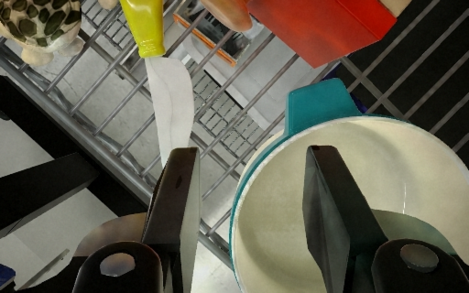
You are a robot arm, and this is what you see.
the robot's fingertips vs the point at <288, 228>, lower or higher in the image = Higher.
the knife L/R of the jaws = Left.
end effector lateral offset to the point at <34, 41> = Left: 0.116 meters.
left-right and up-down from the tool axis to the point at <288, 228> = Right: 0.030 meters and down: 0.097 meters.
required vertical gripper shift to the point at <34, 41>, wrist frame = Up: 0.020 meters.
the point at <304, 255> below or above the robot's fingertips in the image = Below.
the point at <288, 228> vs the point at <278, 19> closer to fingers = The point at <278, 19>.
